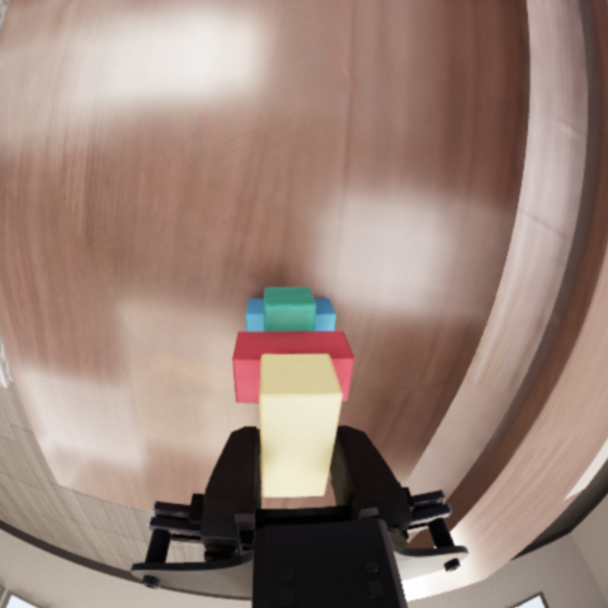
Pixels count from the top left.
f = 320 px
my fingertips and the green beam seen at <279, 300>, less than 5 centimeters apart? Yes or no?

No

